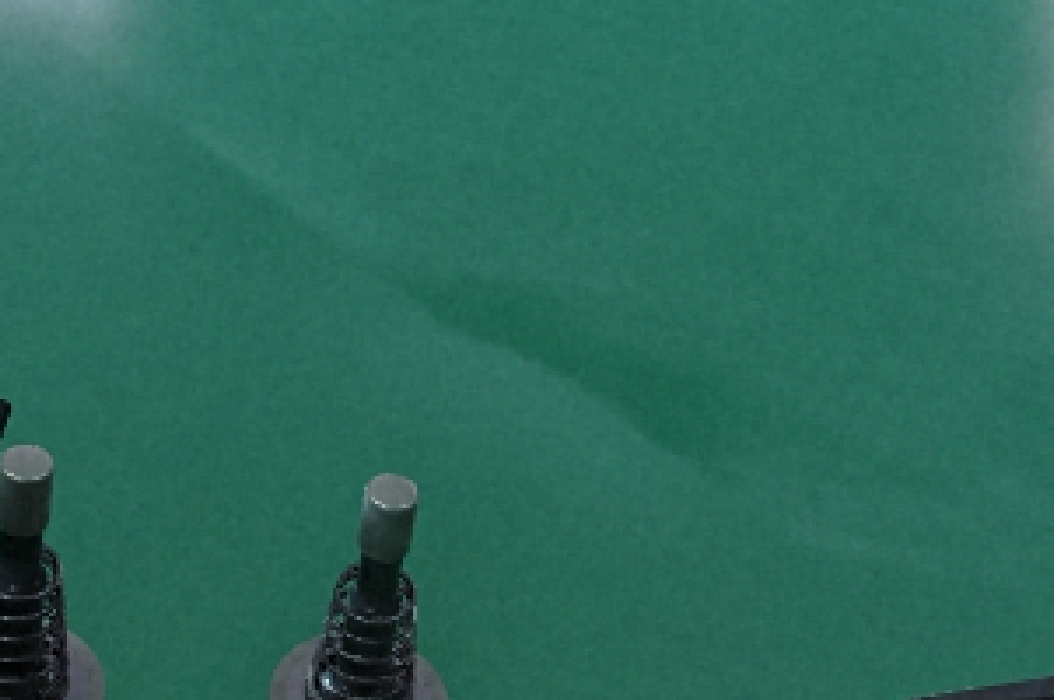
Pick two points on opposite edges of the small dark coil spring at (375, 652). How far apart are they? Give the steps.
Physical size ~ 1.7 cm
Endpoints: (319, 640), (416, 662)
Size in the image = sqrt((416 - 319)**2 + (662 - 640)**2) = 99 px
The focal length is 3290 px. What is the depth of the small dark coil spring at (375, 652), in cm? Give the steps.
Distance from the camera = focal length * physical size / size in the image = 3290 * 1.7 / 99 = 56.5 cm
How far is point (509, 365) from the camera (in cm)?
67.4
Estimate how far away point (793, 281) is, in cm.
69.9
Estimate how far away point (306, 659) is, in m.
0.57
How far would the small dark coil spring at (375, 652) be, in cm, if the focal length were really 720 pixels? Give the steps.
Distance from the camera = focal length * physical size / size in the image = 720 * 1.7 / 99 = 12.4 cm
